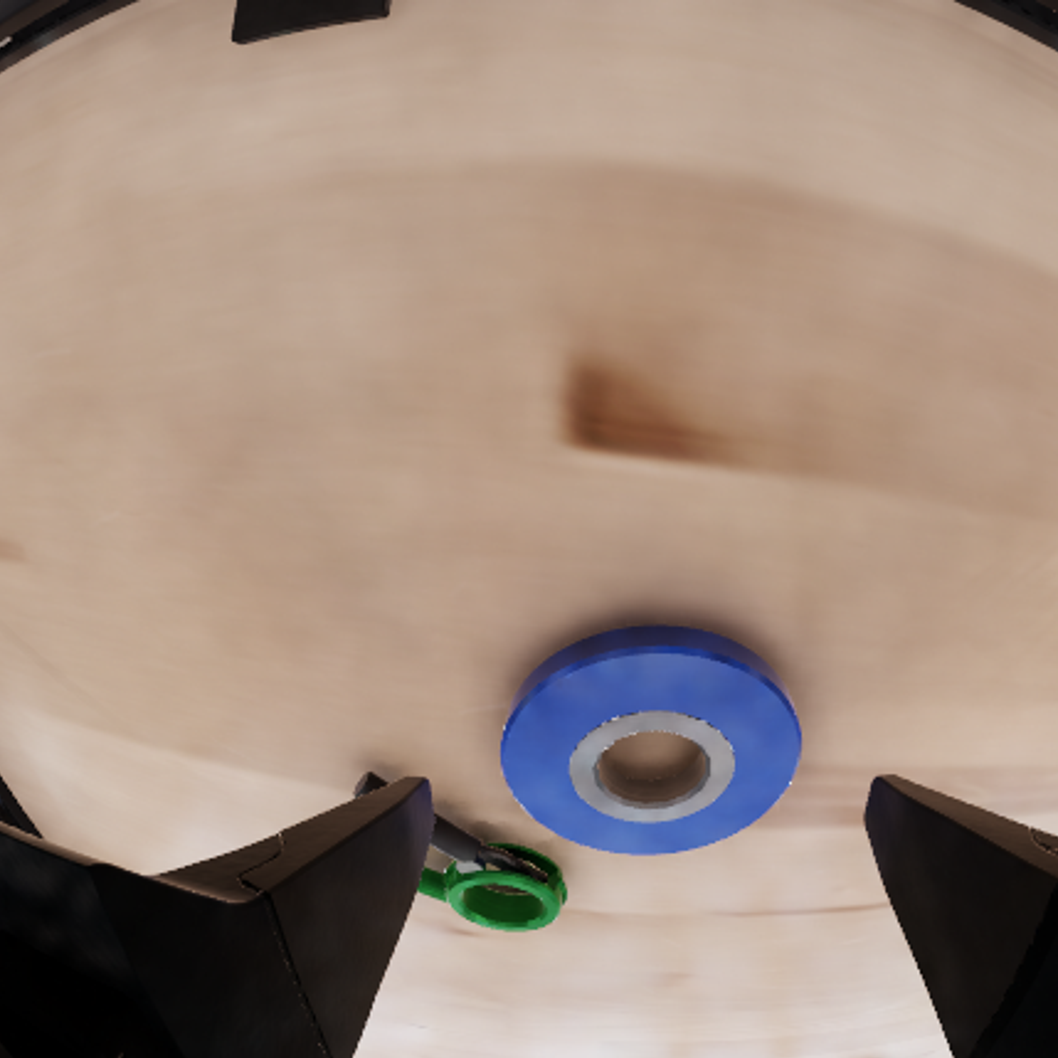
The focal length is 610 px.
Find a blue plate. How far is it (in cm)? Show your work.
Location: (738, 765)
Edges: (501, 739), (801, 739)
Span in the image = 801 - 501 = 300 px
Actual span ≈ 6.1 cm
Depth = focal length * actual span / span in the image = 610 * 6.1 / 300 = 12.4 cm
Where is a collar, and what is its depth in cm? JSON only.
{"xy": [519, 918], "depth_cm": 15.7}
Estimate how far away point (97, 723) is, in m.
0.143
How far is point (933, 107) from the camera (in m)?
0.063
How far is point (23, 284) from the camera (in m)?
0.078
